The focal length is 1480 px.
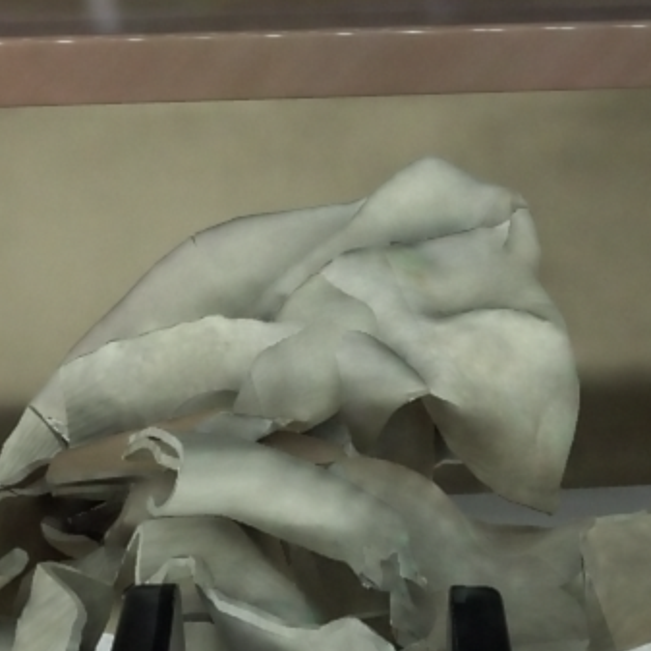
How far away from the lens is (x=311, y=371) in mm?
246

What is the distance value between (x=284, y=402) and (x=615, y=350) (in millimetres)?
335

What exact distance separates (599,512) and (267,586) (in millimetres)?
235

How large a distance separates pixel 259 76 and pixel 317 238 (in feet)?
0.274

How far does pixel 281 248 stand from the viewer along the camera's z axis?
31.0 centimetres

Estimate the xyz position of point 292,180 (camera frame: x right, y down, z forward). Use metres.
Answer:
(-0.011, -0.051, 0.522)

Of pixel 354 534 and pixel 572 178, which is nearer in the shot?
pixel 354 534

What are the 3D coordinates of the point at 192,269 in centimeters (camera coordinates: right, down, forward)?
(-2.8, -1.2, 31.5)

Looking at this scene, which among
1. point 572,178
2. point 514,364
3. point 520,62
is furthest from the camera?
point 572,178

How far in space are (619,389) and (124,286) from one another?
0.191 meters

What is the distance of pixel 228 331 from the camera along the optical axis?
0.263m

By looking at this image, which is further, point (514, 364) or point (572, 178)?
point (572, 178)

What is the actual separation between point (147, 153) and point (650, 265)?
187 millimetres

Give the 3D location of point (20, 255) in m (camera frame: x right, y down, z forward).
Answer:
(-0.108, -0.025, 0.526)

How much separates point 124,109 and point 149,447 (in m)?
0.295

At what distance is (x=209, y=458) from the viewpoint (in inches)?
8.11

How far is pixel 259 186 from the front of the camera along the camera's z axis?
0.522 meters

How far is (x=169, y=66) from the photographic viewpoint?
1.239ft

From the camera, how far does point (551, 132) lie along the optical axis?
1.707ft

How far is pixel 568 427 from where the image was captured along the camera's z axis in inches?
10.07

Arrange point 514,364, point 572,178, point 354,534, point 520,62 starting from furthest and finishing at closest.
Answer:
point 572,178 > point 520,62 > point 514,364 > point 354,534

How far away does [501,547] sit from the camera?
0.800 ft
